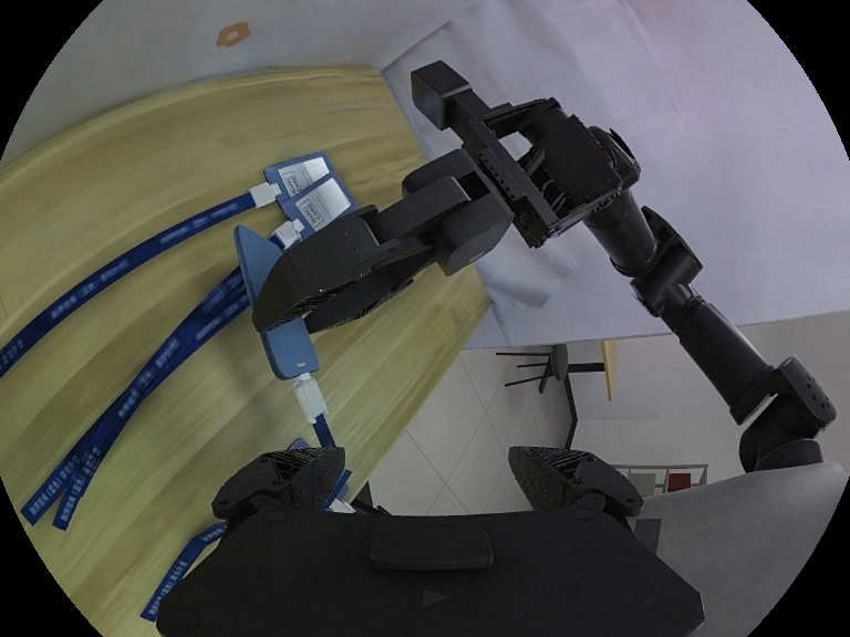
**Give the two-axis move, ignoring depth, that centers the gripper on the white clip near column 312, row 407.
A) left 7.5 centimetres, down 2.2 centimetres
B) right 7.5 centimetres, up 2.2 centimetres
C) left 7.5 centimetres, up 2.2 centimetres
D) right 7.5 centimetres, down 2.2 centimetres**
C) left 7.5 centimetres, up 2.2 centimetres

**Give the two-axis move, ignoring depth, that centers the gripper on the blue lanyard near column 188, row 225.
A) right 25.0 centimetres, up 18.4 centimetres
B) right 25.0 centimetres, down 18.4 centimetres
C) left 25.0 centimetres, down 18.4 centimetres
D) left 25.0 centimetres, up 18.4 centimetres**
D) left 25.0 centimetres, up 18.4 centimetres

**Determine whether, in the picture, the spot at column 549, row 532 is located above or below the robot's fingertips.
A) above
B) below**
B) below

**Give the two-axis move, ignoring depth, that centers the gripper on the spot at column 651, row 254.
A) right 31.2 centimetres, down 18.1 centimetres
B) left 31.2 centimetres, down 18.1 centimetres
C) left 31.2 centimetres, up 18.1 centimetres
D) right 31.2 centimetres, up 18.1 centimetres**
D) right 31.2 centimetres, up 18.1 centimetres

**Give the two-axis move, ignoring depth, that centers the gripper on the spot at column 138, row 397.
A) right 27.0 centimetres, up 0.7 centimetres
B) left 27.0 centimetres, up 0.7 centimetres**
B) left 27.0 centimetres, up 0.7 centimetres

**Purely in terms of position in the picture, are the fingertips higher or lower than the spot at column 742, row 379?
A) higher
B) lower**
B) lower

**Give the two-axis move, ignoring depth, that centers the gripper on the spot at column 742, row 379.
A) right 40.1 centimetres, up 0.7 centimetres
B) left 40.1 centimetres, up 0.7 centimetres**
A) right 40.1 centimetres, up 0.7 centimetres

